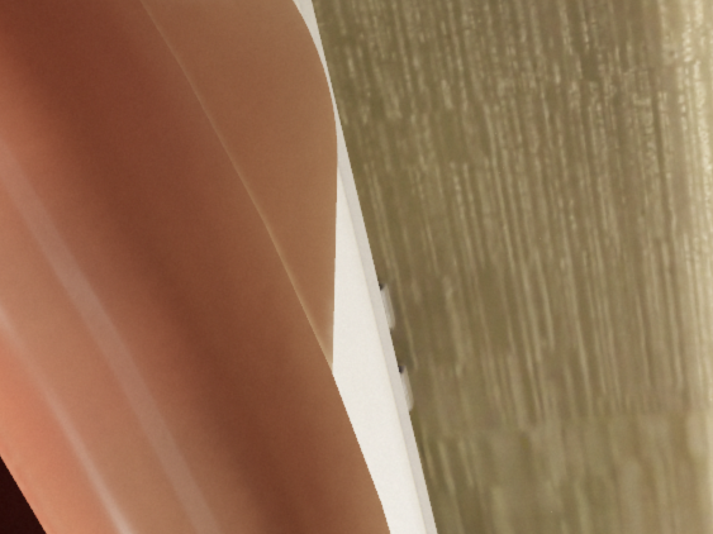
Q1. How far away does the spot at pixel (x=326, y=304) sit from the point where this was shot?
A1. 16.0 centimetres

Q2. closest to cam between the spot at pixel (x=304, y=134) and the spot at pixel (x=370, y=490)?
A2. The spot at pixel (x=370, y=490)

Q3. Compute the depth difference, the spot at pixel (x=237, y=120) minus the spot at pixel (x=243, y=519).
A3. 7.7 centimetres

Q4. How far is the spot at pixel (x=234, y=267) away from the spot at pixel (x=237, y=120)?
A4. 7.6 centimetres

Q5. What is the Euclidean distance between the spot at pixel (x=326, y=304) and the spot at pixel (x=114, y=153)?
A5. 12.1 centimetres

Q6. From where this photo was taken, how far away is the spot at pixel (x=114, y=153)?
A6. 4.0 centimetres

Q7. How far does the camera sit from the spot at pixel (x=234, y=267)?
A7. 4.7 centimetres

